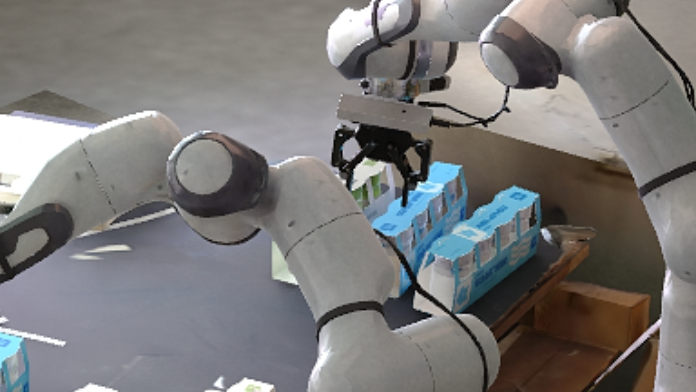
Which one is closer to the lens, the point at column 504, row 242 or the point at column 214, row 240, in this image?
Of the point at column 504, row 242 and the point at column 214, row 240, the shallower in depth is the point at column 214, row 240.
Which one is closer to the lens, the point at column 473, row 160 or the point at column 370, row 24, in this image?
Of the point at column 473, row 160 and the point at column 370, row 24, the shallower in depth is the point at column 370, row 24.
please estimate depth for the point at column 513, row 264
Use meters.
From where the picture was taken, the point at column 513, row 264 is about 5.10 m away.
Give me the range from the camera to the blue yoghurt pack at column 497, row 245. Use meters.
Measured from the camera, the blue yoghurt pack at column 497, row 245 is 5.02 m away.
How far from the camera would you say the point at column 15, row 285 is, in meters?
The point at column 15, row 285 has a depth from the camera of 5.03 m.
What's the range from the camera to the point at column 606, row 340, in meters?
The distance from the camera to the point at column 606, row 340 is 5.17 m.
Could you work out the distance between the point at column 370, row 24 and the blue yoghurt pack at column 497, row 245, in meters?
The straight-line distance between the point at column 370, row 24 and the blue yoghurt pack at column 497, row 245 is 0.48 m.
